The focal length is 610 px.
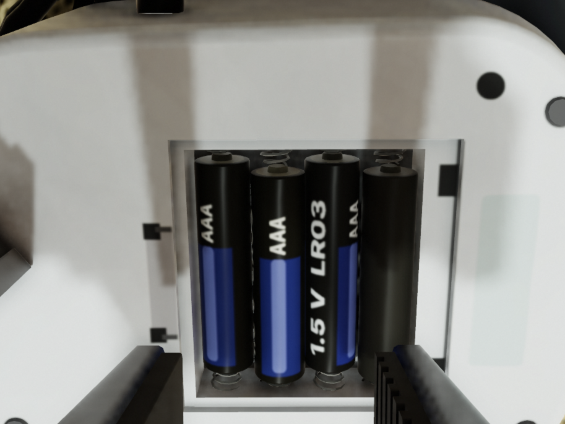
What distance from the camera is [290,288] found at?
4.68 inches

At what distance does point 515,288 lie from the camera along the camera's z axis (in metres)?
0.115

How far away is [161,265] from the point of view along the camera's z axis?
0.375 ft

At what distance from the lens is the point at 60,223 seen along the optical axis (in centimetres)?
11.2

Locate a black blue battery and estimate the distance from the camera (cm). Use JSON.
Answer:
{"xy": [226, 189], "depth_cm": 11.3}

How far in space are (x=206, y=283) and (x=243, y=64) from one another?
43 millimetres

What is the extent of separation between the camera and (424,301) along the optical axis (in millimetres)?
117

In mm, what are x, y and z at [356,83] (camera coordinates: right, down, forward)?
(13, -22, 105)

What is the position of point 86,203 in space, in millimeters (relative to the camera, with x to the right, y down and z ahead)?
(-35, -1, 111)

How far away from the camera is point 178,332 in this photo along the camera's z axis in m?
0.118

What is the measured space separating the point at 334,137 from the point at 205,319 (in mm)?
45

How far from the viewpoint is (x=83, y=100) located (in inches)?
4.18

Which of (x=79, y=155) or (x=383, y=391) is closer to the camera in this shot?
(x=383, y=391)

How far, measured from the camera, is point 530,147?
10.7 cm

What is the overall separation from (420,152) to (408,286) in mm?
26

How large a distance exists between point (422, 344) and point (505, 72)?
0.053 metres
